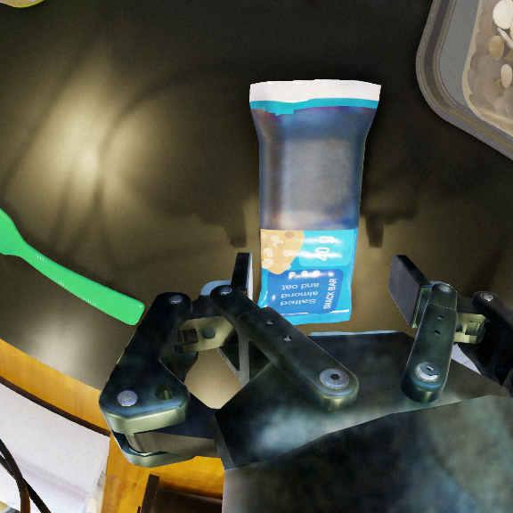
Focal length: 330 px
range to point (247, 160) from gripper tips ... 6.7 centimetres
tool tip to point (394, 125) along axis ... 1.7 centimetres
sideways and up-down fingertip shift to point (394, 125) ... right: 4.0 centimetres; up: 7.4 centimetres
